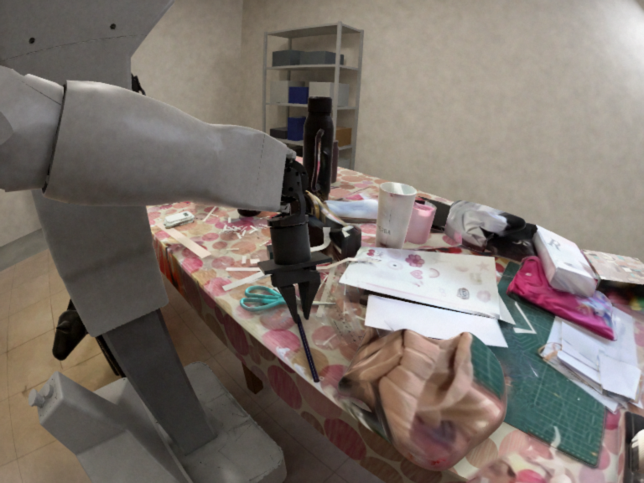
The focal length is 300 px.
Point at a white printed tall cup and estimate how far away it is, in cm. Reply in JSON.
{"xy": [396, 203], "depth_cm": 61.5}
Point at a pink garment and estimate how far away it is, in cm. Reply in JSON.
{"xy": [589, 315], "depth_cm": 44.7}
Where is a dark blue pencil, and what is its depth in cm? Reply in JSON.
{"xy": [314, 371], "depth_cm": 38.3}
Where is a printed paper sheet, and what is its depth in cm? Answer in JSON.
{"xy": [472, 283], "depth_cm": 54.4}
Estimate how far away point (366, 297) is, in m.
0.517
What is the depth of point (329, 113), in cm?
81.7
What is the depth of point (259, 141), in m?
0.314
